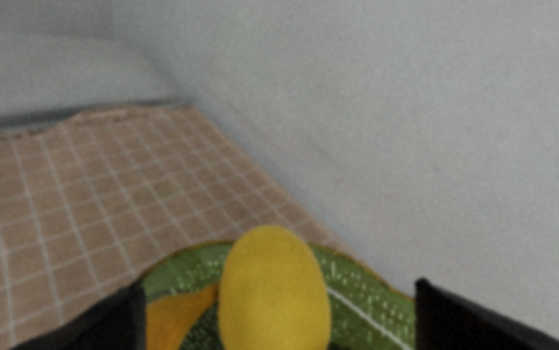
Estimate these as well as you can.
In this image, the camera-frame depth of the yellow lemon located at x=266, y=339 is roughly 0.171 m.
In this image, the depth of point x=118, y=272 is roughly 0.402 m.
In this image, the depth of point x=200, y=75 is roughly 0.755 m.
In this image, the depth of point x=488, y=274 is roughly 0.418 m.
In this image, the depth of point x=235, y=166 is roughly 0.619 m.
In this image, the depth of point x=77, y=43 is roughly 0.914 m.
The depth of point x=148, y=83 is 0.810 m.
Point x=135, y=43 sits 0.998 m from the camera.
